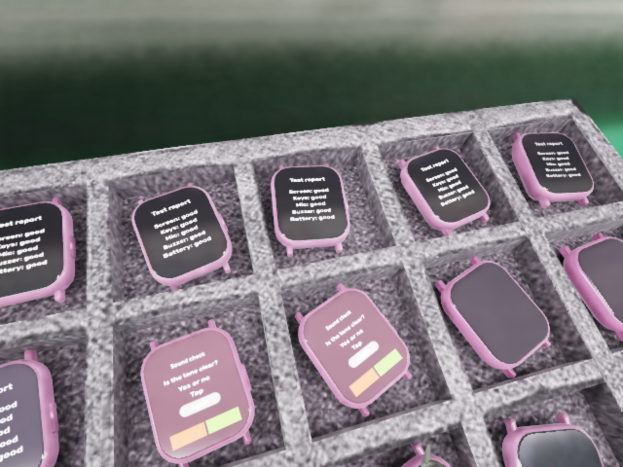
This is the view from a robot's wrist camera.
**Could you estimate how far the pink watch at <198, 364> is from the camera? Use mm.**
around 144 mm

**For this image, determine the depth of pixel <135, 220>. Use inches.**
around 6.5 in

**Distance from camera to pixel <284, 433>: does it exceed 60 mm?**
yep

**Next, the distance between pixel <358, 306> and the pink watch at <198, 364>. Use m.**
around 0.071 m

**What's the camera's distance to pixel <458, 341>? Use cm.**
around 17.2 cm

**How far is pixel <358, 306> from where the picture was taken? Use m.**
around 0.161 m

